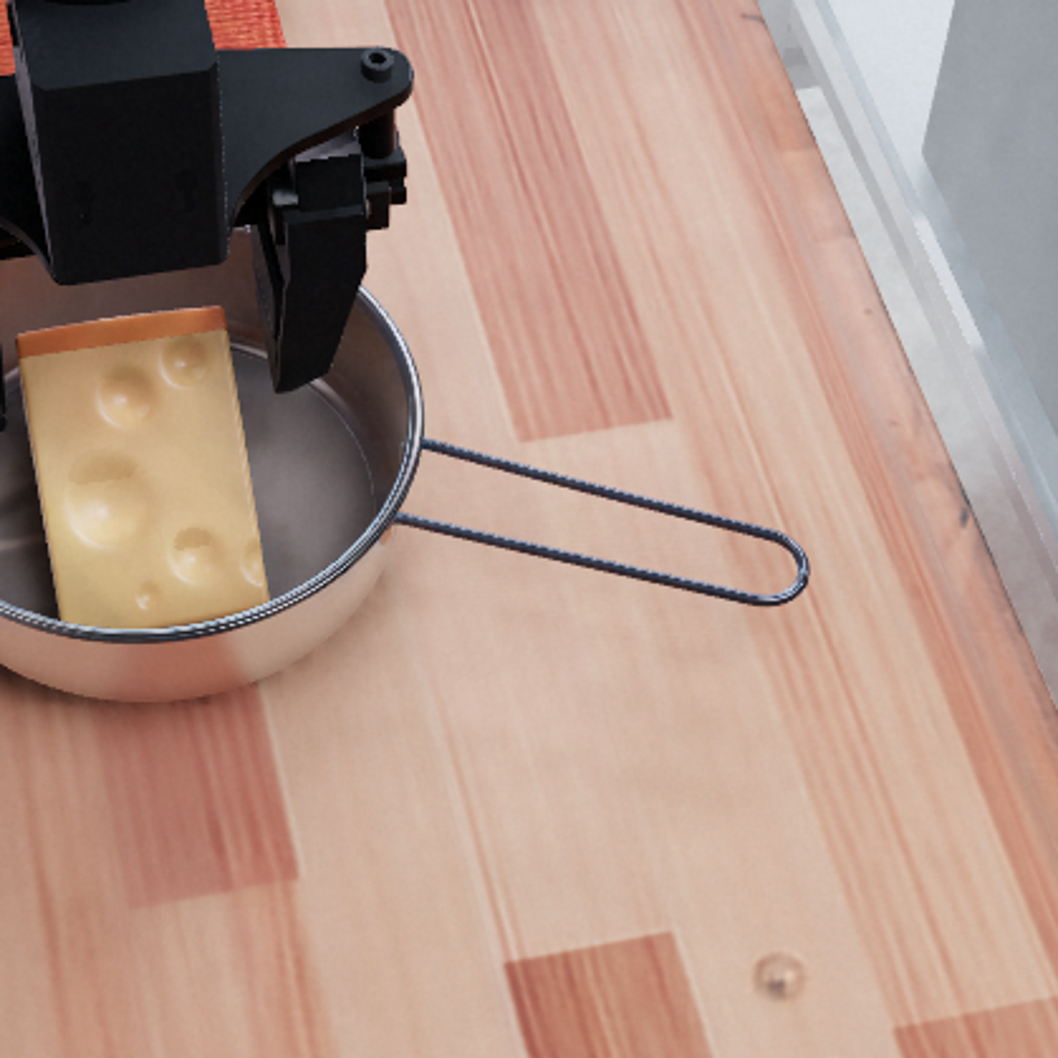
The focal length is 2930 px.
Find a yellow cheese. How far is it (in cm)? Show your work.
Position in the image: (180, 554)
Opposite edges: (37, 488), (246, 456)
Apparent size = sqrt((246 - 37)^2 + (488 - 456)^2) = 211 px
Real size ≈ 3.8 cm
Depth = focal length * real size / apparent size = 2930 * 3.8 / 211 = 52.8 cm
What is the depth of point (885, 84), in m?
1.151
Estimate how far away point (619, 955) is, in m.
0.502
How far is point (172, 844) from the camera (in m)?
0.511
